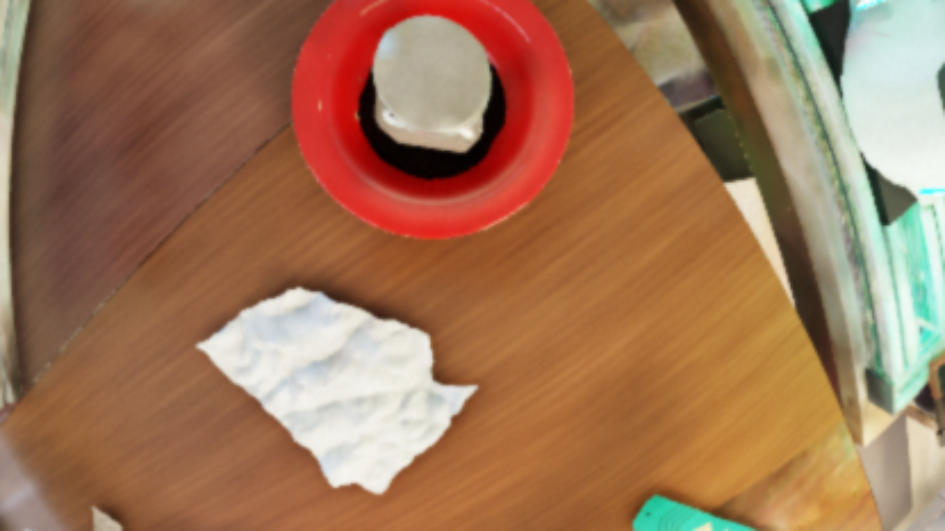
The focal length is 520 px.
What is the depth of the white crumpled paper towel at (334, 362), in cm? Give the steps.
True span ≈ 13.3 cm
Opposite edges: (272, 298), (421, 452)
Apparent span = √((421 - 272)² + (452 - 298)²) = 214 px
Distance = focal length · true span / apparent span = 520 · 13.3 / 214 = 32.3 cm
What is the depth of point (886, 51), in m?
0.231
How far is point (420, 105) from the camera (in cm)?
18.7
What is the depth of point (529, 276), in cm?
31.0
